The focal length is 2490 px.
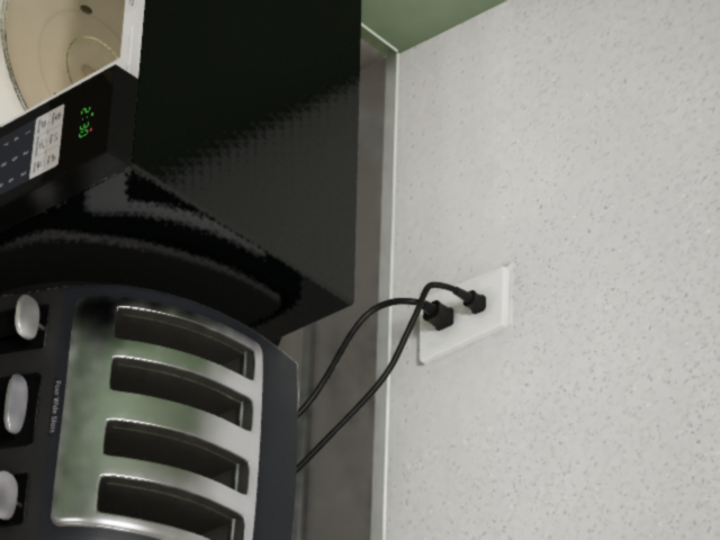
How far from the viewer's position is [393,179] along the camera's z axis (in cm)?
275.4

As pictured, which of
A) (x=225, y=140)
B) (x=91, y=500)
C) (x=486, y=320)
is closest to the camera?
(x=91, y=500)

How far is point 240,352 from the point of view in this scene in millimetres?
2256

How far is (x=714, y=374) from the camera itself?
231.5cm

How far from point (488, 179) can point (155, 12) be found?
1.825 feet

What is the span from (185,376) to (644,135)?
59.8 cm

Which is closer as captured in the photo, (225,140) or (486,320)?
(225,140)

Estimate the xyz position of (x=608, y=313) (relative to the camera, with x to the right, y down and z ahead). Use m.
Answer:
(0.243, 0.042, 2.445)

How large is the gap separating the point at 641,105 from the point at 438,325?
308 millimetres

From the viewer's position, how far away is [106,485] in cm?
211.7

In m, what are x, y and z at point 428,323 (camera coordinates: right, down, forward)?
(0.071, 0.056, 2.603)

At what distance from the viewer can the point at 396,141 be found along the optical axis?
278.4 centimetres

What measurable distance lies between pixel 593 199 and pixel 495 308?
149mm

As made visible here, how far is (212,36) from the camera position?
227.4cm

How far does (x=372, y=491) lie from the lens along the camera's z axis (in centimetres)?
252.4

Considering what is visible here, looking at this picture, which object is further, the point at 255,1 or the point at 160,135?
the point at 255,1

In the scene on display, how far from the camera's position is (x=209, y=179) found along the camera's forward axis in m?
2.196

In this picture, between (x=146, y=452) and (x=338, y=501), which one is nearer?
(x=146, y=452)

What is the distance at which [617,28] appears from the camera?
2626mm

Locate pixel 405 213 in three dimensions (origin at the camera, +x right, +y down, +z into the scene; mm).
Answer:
(50, -62, 2726)

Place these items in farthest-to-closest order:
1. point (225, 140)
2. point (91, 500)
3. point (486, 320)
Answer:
1. point (486, 320)
2. point (225, 140)
3. point (91, 500)

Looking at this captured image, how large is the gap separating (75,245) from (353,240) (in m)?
0.271

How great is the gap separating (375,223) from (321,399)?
0.688 feet
